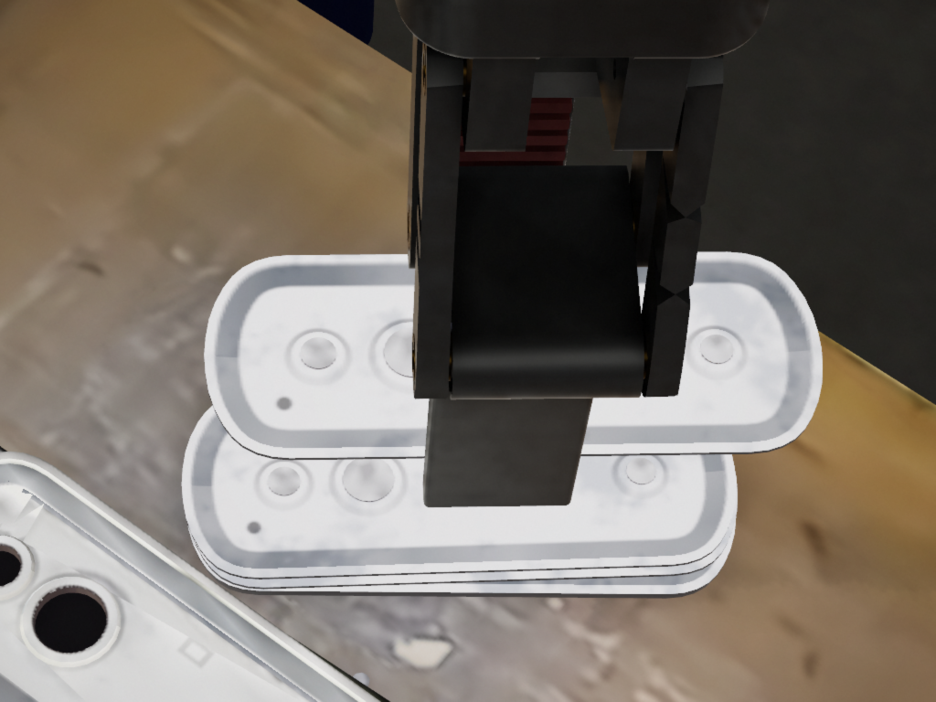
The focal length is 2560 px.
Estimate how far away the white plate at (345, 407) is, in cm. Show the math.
Physical size ≈ 2.9 cm
Edges: (204, 358), (384, 356)
Size in pixels = √((384 - 204)² + (358 - 356)²) = 180 px
Depth = focal length × physical size / size in pixels = 2560 × 2.9 / 180 = 41.2 cm
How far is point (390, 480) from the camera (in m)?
0.456
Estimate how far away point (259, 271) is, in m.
0.416
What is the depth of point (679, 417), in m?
0.407
